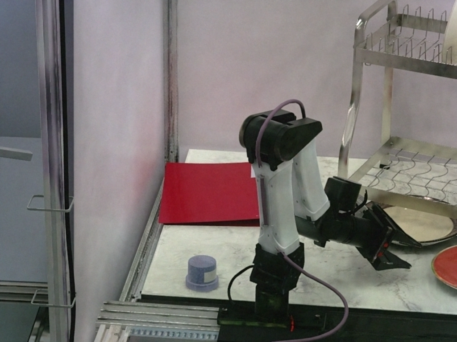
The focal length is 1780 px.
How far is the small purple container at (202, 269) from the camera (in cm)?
337.6
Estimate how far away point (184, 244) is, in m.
3.624
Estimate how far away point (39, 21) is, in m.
2.838
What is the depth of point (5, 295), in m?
3.407
